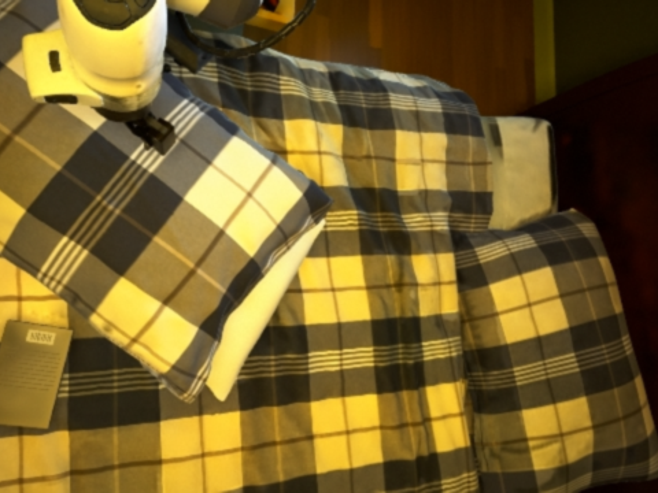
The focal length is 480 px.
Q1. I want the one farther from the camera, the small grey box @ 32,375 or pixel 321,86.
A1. Probably pixel 321,86.

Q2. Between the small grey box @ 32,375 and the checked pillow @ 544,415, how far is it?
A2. It's about 1.081 m.

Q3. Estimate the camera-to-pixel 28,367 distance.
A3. About 0.821 m from the camera.

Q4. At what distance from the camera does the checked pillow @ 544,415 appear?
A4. 1.148 m from the camera.

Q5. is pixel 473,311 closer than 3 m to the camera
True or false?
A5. True.

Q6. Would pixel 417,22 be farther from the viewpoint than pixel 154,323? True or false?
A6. True.

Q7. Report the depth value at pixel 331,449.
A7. I'd estimate 1.019 m.

